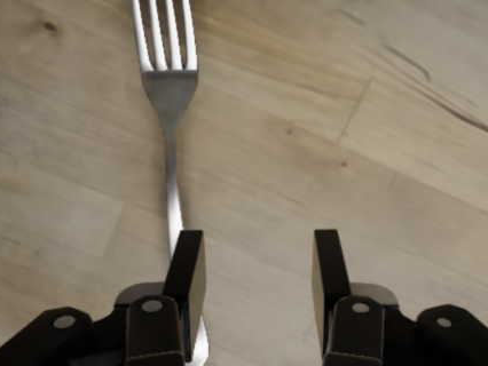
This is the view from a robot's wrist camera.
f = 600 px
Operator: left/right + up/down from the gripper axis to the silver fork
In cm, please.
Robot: That's 4.1 centimeters to the left and 2.4 centimeters up.
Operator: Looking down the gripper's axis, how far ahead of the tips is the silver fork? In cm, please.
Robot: Roughly 9.0 centimeters.
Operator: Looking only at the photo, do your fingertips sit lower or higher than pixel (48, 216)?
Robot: The fingertips are lower in the photo.
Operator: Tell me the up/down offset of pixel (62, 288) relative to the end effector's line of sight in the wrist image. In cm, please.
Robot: Pixel (62, 288) is 7.2 centimeters down.
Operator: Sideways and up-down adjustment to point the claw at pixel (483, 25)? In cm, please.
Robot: Move 9.5 centimeters to the right and 5.4 centimeters up to align with pixel (483, 25).
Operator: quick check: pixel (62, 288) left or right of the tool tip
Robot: Left, judging by the image.
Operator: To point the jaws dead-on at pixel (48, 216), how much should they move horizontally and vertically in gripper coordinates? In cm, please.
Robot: Aligning the claw with pixel (48, 216) in gripper coordinates takes 10.1 centimeters to the left and 3.3 centimeters down.
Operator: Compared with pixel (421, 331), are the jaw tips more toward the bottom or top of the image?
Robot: The jaw tips are closer to the top edge than pixel (421, 331).
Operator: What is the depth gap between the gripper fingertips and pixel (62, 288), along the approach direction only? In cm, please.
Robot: I'd say 8.8 centimeters.
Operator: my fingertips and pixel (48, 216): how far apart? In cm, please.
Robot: It measures 14.0 centimeters.
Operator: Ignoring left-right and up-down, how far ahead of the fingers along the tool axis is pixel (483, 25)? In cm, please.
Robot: 9.8 centimeters ahead.
